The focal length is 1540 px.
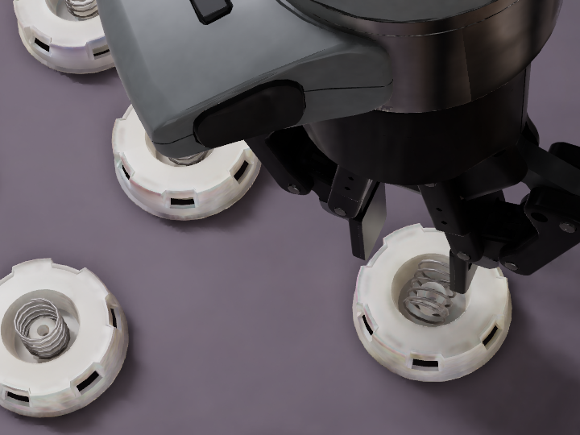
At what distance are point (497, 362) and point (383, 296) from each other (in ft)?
0.176

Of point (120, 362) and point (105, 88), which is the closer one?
point (120, 362)

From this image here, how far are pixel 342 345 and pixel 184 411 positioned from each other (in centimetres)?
7.0

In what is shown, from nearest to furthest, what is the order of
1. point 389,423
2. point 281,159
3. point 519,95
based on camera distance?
point 519,95 → point 281,159 → point 389,423

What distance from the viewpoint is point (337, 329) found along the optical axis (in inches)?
24.99

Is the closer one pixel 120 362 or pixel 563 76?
pixel 120 362

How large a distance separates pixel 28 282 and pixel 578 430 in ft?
0.761

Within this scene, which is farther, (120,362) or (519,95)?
(120,362)

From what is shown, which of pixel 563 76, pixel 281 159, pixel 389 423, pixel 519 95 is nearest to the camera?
pixel 519 95

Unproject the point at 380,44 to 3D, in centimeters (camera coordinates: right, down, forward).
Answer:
(2.3, -4.4, 39.4)

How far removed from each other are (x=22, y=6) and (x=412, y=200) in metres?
0.200

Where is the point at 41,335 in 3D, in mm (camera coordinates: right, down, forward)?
(-103, 49, 637)

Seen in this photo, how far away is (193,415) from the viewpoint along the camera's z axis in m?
0.623

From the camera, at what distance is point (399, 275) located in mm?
627

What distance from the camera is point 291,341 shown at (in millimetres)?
634

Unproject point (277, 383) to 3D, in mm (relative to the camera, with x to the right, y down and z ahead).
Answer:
(-5, 68, 626)

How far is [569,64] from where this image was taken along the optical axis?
68.3 cm

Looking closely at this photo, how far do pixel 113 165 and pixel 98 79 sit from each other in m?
0.046

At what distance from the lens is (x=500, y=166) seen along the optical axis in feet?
1.606

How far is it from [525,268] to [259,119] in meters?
0.160

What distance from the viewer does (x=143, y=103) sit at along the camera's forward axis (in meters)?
0.410

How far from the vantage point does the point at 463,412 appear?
24.15 inches

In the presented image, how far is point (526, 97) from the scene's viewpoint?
47.6cm
